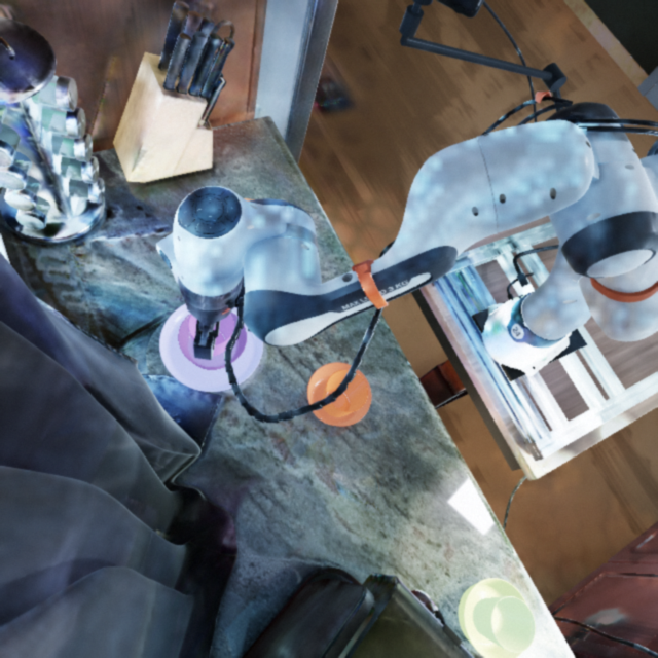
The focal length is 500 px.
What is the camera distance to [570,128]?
0.515 m

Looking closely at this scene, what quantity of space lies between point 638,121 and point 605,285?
0.302m

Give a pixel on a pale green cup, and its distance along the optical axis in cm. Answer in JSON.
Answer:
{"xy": [517, 620], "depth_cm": 82.2}

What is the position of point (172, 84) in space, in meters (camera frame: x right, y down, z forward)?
(-0.273, -0.426, 0.874)

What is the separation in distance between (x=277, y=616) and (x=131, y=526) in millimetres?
455

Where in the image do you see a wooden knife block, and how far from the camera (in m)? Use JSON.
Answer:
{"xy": [167, 128], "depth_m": 0.937}

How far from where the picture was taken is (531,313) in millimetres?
1016

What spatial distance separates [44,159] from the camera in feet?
2.639

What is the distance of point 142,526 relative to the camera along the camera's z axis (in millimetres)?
482

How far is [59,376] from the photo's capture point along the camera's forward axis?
311 millimetres

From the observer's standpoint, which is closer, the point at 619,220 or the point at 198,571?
the point at 619,220

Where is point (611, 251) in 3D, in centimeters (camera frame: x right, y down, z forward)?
(31.0, -8.5, 55.0)

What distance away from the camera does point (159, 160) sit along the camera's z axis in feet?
3.301

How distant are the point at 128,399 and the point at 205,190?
0.276 m

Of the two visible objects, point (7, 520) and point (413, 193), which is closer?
point (7, 520)

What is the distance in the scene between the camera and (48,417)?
318 mm

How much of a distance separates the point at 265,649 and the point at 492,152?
68.0 centimetres

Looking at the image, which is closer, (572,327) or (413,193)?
(413,193)

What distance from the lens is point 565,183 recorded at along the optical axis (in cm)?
51.6
